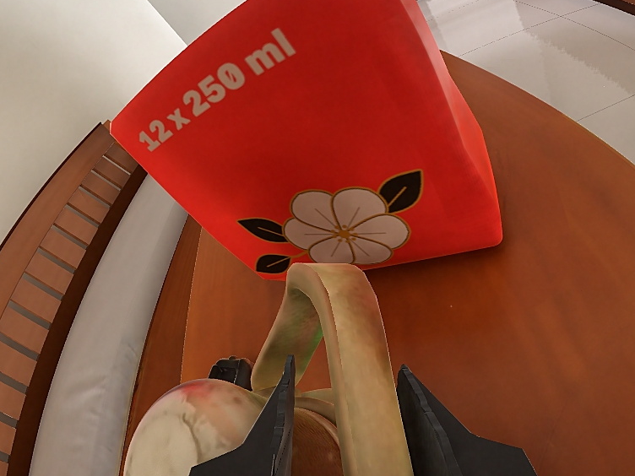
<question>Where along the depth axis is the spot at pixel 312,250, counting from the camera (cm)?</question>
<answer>28.8 cm</answer>
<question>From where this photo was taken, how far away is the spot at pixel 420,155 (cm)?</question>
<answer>19.9 cm</answer>
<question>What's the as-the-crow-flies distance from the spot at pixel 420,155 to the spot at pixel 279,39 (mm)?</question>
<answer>110 mm</answer>
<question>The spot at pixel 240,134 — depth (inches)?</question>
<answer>8.2 in</answer>
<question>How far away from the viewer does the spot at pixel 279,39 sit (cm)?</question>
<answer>15.6 cm</answer>
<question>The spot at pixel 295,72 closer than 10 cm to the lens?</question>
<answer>no</answer>
